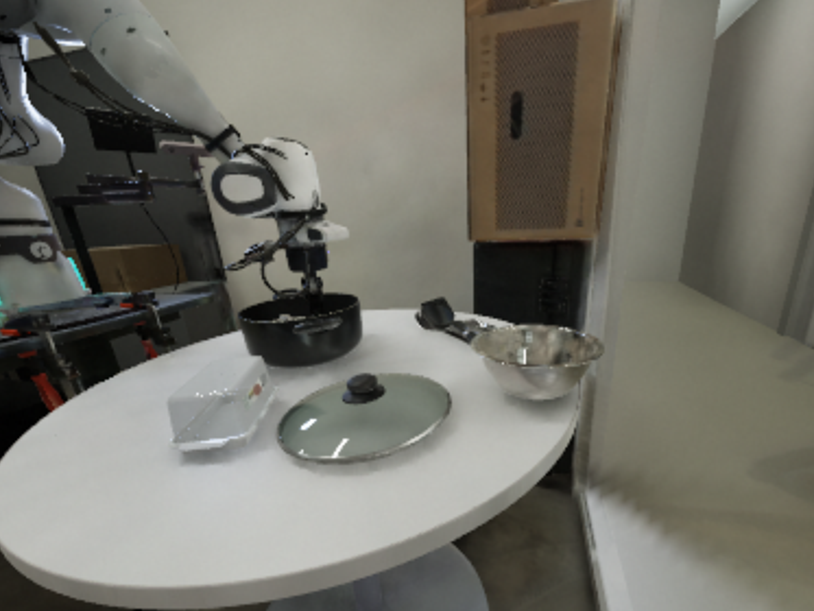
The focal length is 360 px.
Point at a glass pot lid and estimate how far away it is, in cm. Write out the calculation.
Pixel: (332, 430)
Edge pixels: (283, 451), (444, 386)
Size in the image = √((444 - 283)² + (451 - 386)²) = 174 px
Actual size ≈ 23.6 cm
Distance = focal length × actual size / size in the image = 360 × 23.6 / 174 = 48.8 cm
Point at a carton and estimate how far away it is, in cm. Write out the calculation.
Pixel: (551, 62)
Edge pixels: (467, 117), (603, 117)
Size in the image = 603 - 467 = 136 px
Actual size ≈ 34.4 cm
Distance = focal length × actual size / size in the image = 360 × 34.4 / 136 = 91.1 cm
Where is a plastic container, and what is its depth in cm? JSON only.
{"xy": [197, 406], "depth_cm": 44.7}
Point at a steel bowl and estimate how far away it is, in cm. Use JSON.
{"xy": [516, 352], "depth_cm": 65.6}
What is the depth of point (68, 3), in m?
0.521
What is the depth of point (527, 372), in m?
0.502
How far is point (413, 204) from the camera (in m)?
1.813
